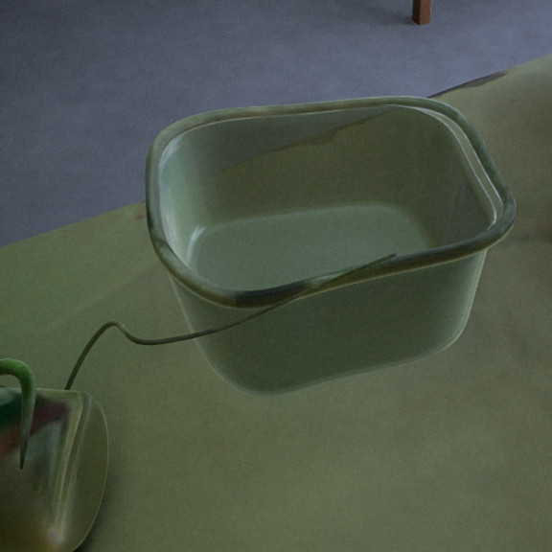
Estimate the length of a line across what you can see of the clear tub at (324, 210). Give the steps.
Physical size ≈ 14.5 cm
Opposite edges: (166, 272), (508, 188)
Size in pixels = √((508 - 166)² + (272 - 188)²) = 352 px
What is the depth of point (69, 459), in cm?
29.1
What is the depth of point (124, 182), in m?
1.633
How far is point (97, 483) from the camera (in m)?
0.317
